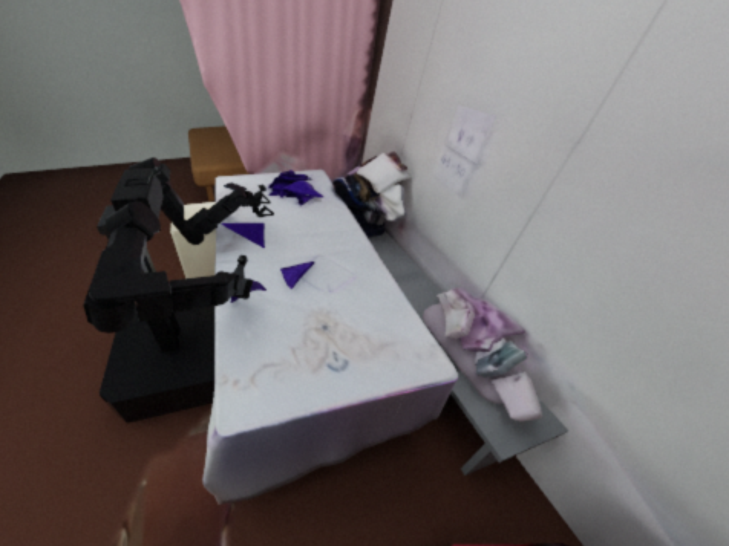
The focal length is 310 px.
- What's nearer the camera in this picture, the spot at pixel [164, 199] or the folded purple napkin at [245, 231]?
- The spot at pixel [164, 199].
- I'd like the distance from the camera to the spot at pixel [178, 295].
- 2.4 feet.
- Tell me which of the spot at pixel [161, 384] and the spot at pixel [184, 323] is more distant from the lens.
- The spot at pixel [184, 323].
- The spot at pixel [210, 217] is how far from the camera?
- 4.7 feet.
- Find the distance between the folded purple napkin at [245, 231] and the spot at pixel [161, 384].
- 2.8 feet.
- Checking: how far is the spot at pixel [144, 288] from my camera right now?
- 2.2 feet.
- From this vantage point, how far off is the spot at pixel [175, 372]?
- 4.6 feet.
